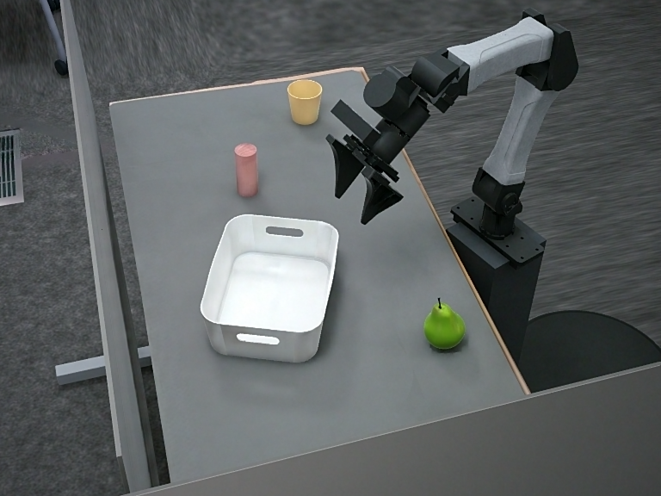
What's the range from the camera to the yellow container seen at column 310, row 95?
Depth: 2.16 m.

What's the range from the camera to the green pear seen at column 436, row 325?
Depth: 1.63 m.

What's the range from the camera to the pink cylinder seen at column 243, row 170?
Depth: 1.91 m.

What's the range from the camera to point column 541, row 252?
Depth: 1.83 m.

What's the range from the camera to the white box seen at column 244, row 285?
Depth: 1.77 m.

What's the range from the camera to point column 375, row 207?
Depth: 1.55 m.

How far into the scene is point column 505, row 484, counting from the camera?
It's 1.09 m away.

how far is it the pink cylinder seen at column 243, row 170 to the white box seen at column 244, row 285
roughly 0.27 m

